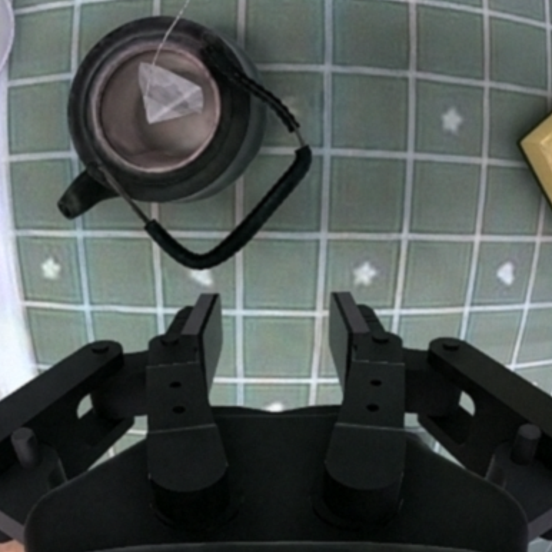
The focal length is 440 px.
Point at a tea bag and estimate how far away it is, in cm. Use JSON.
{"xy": [183, 92], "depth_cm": 18.6}
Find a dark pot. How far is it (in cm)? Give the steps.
Position in the image: (152, 165)
Edge pixels: (147, 233), (227, 36)
Size in pixels = sqrt((227 - 147)**2 + (233 - 36)**2) = 213 px
True size ~ 9.0 cm
Depth = focal length * true size / size in pixels = 440 * 9.0 / 213 = 18.6 cm
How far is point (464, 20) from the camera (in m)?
0.22
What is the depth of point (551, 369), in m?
0.28
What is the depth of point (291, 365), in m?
0.27
